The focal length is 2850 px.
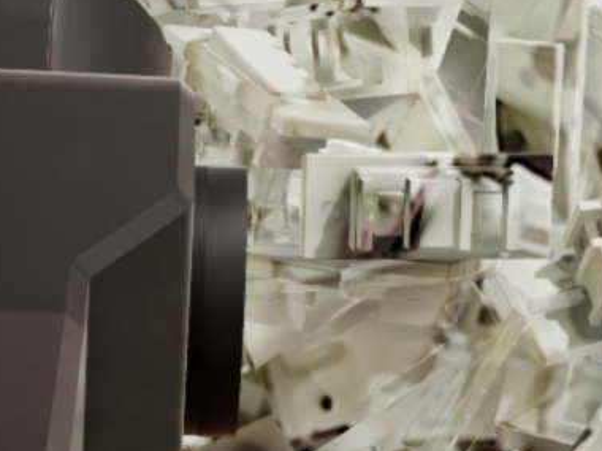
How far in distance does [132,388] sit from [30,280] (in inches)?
0.96

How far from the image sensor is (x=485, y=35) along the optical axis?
0.69 meters

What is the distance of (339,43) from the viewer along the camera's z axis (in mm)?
652

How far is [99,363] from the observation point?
31.6cm

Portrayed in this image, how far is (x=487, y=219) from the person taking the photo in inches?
24.19

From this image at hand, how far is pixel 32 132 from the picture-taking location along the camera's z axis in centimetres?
34.1

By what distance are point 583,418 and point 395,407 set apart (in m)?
0.05

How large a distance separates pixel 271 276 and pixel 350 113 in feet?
0.13

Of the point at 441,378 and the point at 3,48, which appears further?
the point at 441,378

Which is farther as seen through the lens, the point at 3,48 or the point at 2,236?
the point at 3,48

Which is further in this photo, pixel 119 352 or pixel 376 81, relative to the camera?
pixel 376 81

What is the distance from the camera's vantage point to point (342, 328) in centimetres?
65.0

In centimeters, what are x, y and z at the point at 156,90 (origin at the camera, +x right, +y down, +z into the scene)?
(-1.8, -1.7, 35.5)

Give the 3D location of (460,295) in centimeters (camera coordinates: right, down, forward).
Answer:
(3.6, 1.6, 63.9)

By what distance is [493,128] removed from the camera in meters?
0.67

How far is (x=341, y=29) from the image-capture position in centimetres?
65.3

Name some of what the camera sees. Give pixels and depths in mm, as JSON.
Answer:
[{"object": "off-white plastic fitting", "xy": [428, 206], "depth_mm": 612}]
